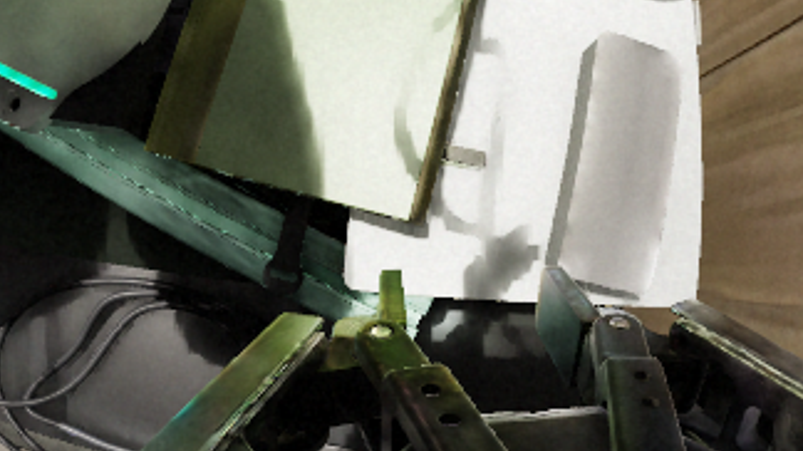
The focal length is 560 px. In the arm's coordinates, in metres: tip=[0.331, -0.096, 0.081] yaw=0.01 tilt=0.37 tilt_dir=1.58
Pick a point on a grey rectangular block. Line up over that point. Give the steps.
Grey rectangular block: at (620, 73)
Going straight down, the gripper lands at: (432, 278)
Offset right in the picture ~ 0.096 m
Offset up in the picture ~ 0.100 m
Picture right, in the arm's axes = (cos(yaw), sin(yaw)) = (cos(0.01), sin(0.01)) = (1.000, 0.010)
Picture up, in the arm's axes = (-sin(yaw), cos(yaw)) = (-0.010, 1.000)
Move = offset right * picture right + offset up * picture up = 0.096 * (1.000, 0.010) + 0.100 * (-0.010, 1.000) = (0.095, 0.101) m
Goal = tip + move = (0.331, -0.096) + (0.095, 0.101) = (0.426, 0.005) m
Distance to move = sqrt(0.095**2 + 0.101**2) = 0.139 m
Already lined up (within 0.02 m)? 0.139 >= 0.02, so no
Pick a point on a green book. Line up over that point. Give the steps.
Green book: at (258, 73)
Going straight down, the gripper lands at: (432, 278)
Offset right in the picture ~ -0.085 m
Offset up in the picture ~ 0.098 m
Picture right, in the arm's axes = (cos(yaw), sin(yaw)) = (cos(0.01), sin(0.01)) = (1.000, 0.010)
Picture up, in the arm's axes = (-sin(yaw), cos(yaw)) = (-0.010, 1.000)
Move = offset right * picture right + offset up * picture up = -0.085 * (1.000, 0.010) + 0.098 * (-0.010, 1.000) = (-0.086, 0.097) m
Goal = tip + move = (0.331, -0.096) + (-0.086, 0.097) = (0.245, 0.001) m
Distance to move = sqrt((-0.086)**2 + 0.097**2) = 0.130 m
Already lined up (within 0.02 m)? 0.130 >= 0.02, so no
